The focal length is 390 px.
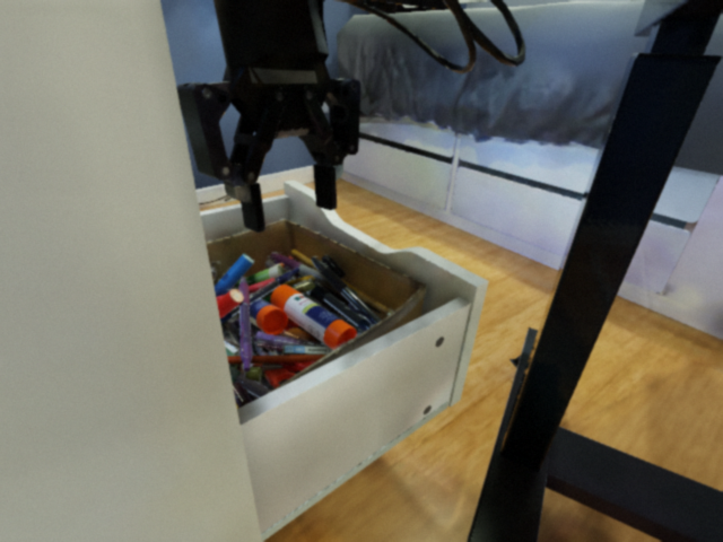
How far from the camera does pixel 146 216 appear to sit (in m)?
0.12

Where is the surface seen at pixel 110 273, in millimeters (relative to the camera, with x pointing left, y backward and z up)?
(78, -120, -1)

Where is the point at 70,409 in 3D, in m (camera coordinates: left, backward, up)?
(0.098, -0.130, -0.047)

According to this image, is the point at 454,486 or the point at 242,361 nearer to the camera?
the point at 242,361

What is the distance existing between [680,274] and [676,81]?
1.00m

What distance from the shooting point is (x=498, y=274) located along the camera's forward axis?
127.8cm

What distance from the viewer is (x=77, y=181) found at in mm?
105

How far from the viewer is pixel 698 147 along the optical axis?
0.94 m

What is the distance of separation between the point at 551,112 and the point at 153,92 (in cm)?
130.9

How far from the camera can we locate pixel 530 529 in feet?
1.48

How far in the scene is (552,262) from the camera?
132.1cm

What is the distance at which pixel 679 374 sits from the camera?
90.2cm

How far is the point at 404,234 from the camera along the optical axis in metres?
1.54

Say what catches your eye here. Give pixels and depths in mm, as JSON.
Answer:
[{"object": "red cylinder", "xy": [237, 298], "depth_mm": 370}, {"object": "navy pen", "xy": [268, 289], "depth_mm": 413}]

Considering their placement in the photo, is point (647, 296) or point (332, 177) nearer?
point (332, 177)

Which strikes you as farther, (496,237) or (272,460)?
(496,237)

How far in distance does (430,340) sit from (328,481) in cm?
13.6

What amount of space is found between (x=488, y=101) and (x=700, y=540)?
48.89 inches
